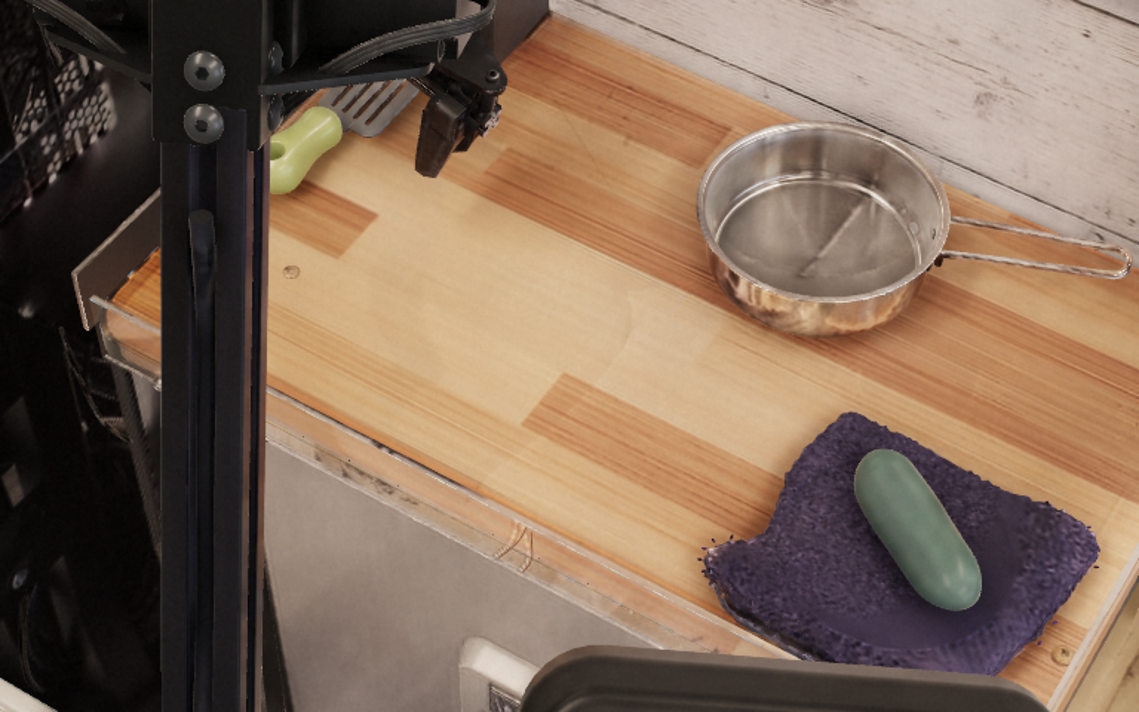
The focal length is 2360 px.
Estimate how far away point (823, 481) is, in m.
0.86
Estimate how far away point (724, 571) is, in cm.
83.3
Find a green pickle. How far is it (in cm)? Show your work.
Position in the image: (889, 508)
Endpoints: (888, 550), (946, 512)
Apparent size = sqrt((946 - 888)^2 + (550 - 512)^2) = 69 px
Physical size ≈ 2.4 cm
Distance from the camera = focal length * physical size / apparent size = 2360 * 2.4 / 69 = 82.1 cm
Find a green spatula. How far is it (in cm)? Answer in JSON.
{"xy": [319, 128], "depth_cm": 96.9}
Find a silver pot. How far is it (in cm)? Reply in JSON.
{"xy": [831, 227], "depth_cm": 95.7}
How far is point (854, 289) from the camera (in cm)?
93.6
